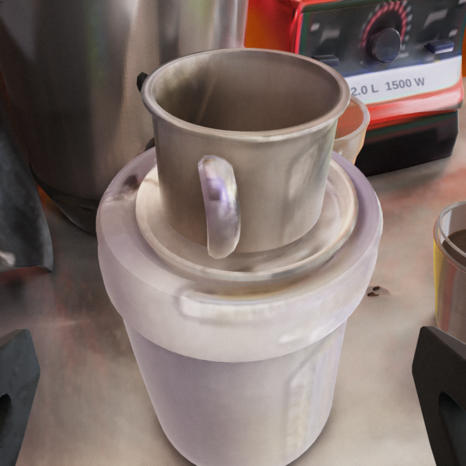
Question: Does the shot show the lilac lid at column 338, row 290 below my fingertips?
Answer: No.

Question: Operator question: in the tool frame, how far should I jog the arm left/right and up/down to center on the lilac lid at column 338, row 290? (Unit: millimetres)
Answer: The in-plane displacement from the gripper axis to the lilac lid at column 338, row 290 amounts to 41 millimeters right and 28 millimeters down.

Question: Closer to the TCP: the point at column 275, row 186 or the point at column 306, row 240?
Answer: The point at column 275, row 186 is the nearer one.

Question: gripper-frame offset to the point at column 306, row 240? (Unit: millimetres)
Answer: In the end effector's own frame, reaching the point at column 306, row 240 takes a move of 31 millimeters right, 18 millimeters down and 82 millimeters forward.

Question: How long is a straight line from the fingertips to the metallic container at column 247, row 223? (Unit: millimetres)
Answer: About 66 millimeters straight-line.

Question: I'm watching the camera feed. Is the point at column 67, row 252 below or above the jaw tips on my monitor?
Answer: In the photo, the point at column 67, row 252 is above the jaw tips.

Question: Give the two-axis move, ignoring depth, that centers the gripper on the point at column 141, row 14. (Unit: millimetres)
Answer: Move the gripper 57 millimeters left and 51 millimeters up.

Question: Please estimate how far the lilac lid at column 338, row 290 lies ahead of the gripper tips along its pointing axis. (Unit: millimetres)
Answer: The lilac lid at column 338, row 290 is 62 millimeters ahead.

